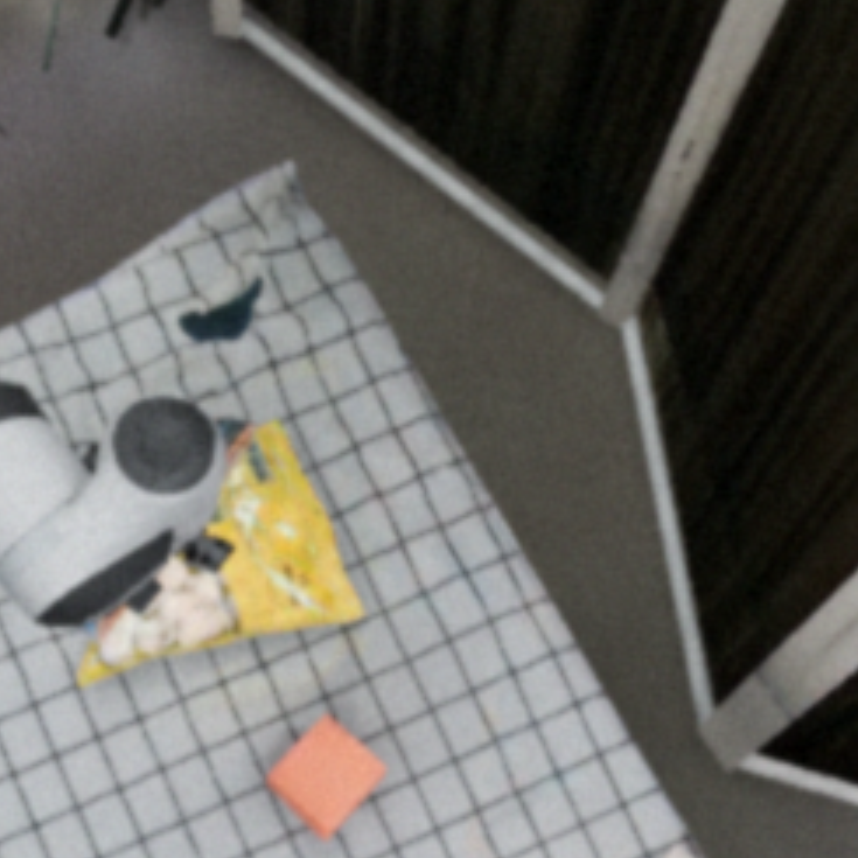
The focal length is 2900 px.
From the camera, how far is the red-orange cube? 2.38 m
0.1 m of clearance, enough for the red-orange cube? (Y/N) Y
